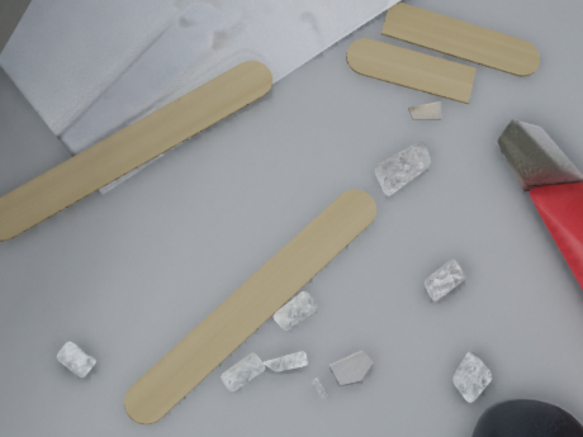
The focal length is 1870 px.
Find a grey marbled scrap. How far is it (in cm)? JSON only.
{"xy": [387, 174], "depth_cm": 86.5}
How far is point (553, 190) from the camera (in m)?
0.863
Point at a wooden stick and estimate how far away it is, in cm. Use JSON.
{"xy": [181, 373], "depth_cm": 81.9}
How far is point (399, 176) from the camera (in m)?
0.862
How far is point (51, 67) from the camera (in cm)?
86.9
